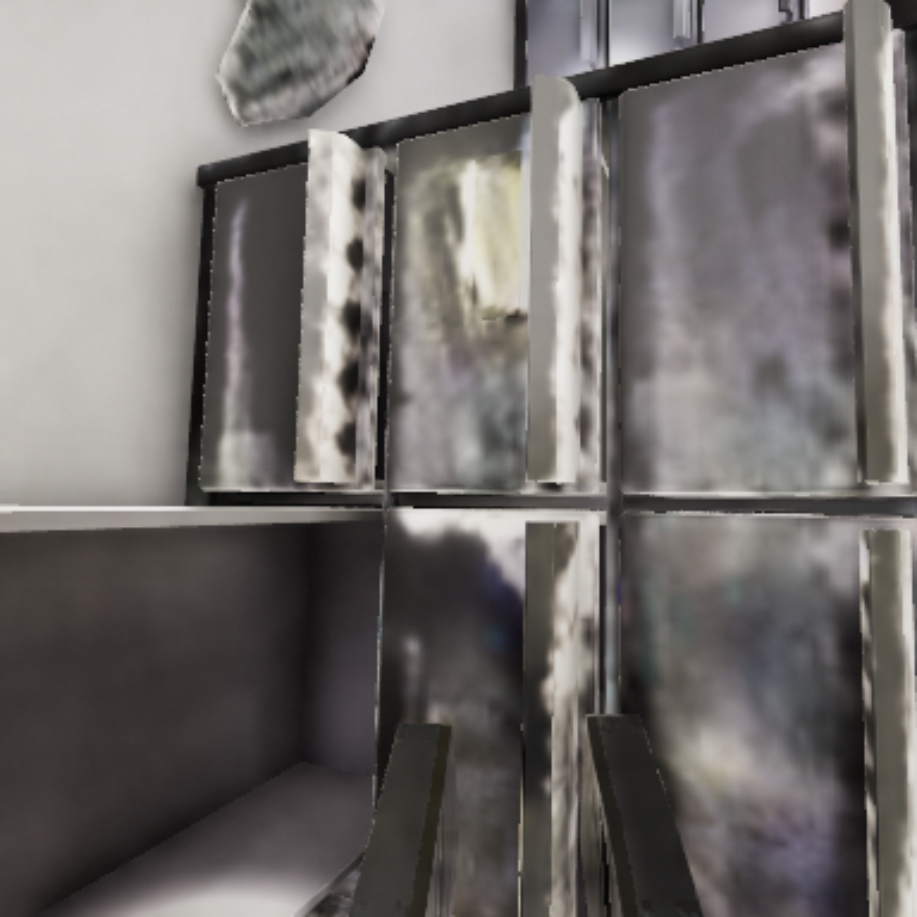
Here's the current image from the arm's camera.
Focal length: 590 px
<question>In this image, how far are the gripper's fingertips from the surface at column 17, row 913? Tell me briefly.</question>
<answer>My estimate: 8.3 cm.</answer>
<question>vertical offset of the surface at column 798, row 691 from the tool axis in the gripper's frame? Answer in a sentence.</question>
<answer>You need 1.0 cm up.</answer>
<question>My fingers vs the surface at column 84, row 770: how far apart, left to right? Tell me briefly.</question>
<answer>Close to 7.4 cm to the left.</answer>
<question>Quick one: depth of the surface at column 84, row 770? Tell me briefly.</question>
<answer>About 10.2 cm from the camera.</answer>
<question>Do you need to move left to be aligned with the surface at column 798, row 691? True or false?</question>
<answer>false</answer>
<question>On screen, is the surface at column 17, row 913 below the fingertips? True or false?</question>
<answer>True.</answer>
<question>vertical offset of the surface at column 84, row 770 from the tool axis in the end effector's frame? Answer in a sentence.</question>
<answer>Move 1.5 cm down.</answer>
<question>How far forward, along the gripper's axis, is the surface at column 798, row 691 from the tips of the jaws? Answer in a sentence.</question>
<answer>That'd be 0.6 cm.</answer>
